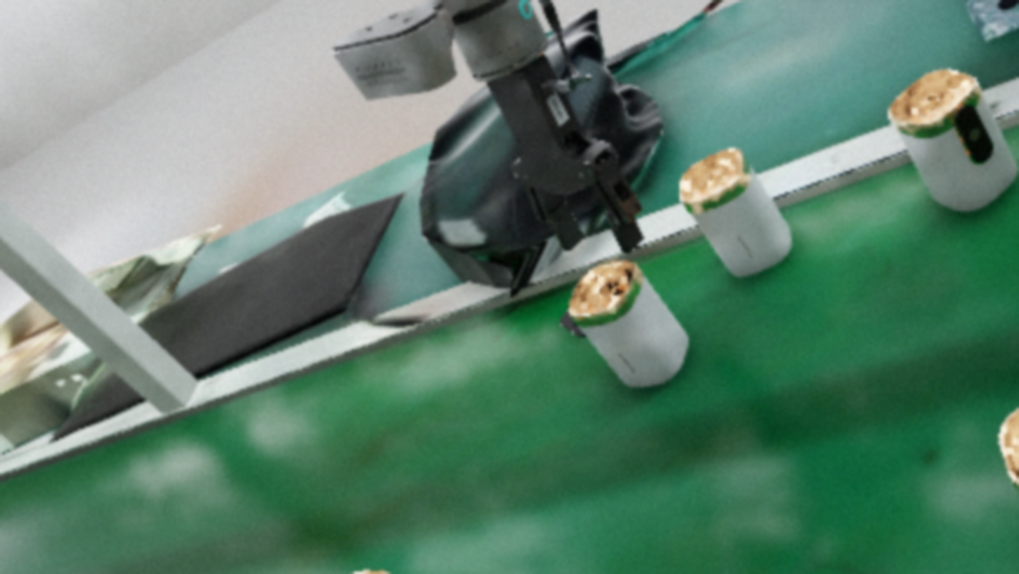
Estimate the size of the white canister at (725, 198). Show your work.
True span ~ 8.8 cm
Edges: (701, 159), (768, 267)
Span in the image = sqrt((768 - 701)**2 + (267 - 159)**2) = 127 px
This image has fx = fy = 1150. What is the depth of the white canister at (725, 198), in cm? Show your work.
Distance from the camera = focal length * true span / span in the image = 1150 * 8.8 / 127 = 79.7 cm
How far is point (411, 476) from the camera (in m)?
0.86
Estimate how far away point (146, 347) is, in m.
1.14
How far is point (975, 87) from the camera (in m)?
0.69
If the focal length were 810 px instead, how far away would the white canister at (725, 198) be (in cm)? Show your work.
Distance from the camera = focal length * true span / span in the image = 810 * 8.8 / 127 = 56.1 cm
